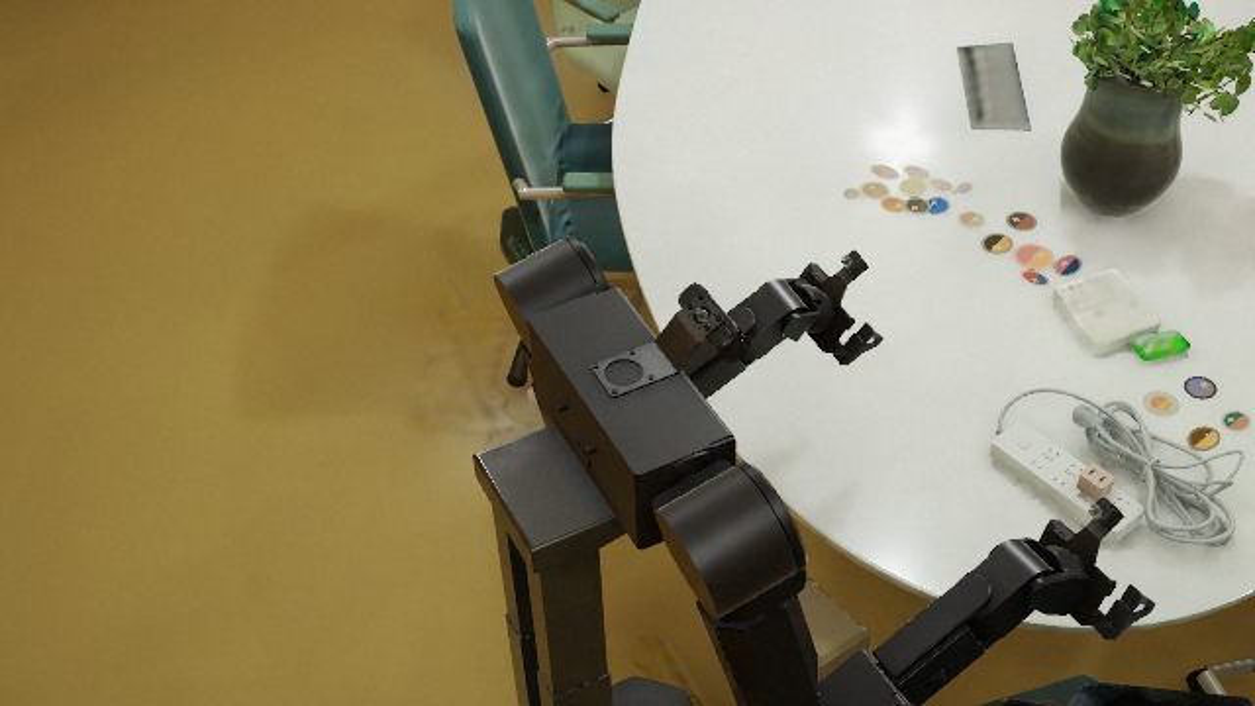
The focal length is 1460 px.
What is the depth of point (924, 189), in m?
2.63
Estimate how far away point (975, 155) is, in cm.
270.0
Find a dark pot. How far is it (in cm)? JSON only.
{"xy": [1112, 177], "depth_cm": 247.0}
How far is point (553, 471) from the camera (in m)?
1.57
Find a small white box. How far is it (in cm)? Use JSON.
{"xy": [1114, 320], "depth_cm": 233.5}
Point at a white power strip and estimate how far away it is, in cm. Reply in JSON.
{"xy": [1028, 461], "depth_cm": 211.3}
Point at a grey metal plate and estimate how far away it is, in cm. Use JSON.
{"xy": [995, 83], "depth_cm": 286.3}
